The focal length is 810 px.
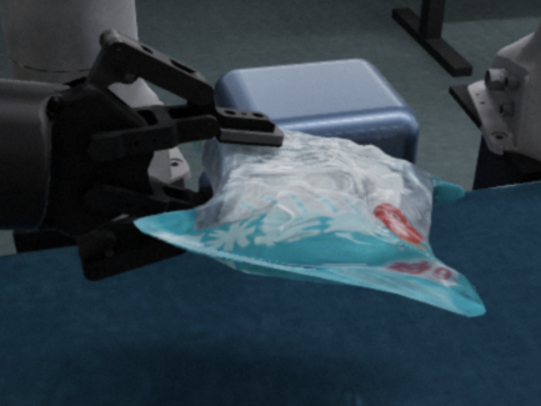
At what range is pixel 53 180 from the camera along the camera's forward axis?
16.10 inches

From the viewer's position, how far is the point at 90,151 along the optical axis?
0.400 meters

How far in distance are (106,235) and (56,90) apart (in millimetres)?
87

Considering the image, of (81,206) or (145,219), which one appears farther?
(81,206)

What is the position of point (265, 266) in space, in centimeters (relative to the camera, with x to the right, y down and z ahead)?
(-0.2, 2.9, 37.0)

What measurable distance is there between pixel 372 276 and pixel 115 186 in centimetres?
14.8

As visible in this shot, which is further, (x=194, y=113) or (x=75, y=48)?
(x=75, y=48)

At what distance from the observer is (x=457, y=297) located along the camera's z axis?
0.341 meters

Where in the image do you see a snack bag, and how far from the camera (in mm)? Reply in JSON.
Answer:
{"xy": [354, 216], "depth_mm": 377}

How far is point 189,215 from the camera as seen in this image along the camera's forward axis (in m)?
0.387

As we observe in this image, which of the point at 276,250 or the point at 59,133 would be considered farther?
the point at 59,133

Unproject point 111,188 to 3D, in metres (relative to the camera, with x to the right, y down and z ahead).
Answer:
(-0.081, -0.008, 0.417)

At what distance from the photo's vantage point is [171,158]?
0.806 m

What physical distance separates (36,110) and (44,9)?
0.278 meters

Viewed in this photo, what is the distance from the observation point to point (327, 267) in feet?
1.175

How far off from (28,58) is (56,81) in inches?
1.14

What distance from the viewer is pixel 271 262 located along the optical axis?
0.361 metres

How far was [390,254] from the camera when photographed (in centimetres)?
36.2
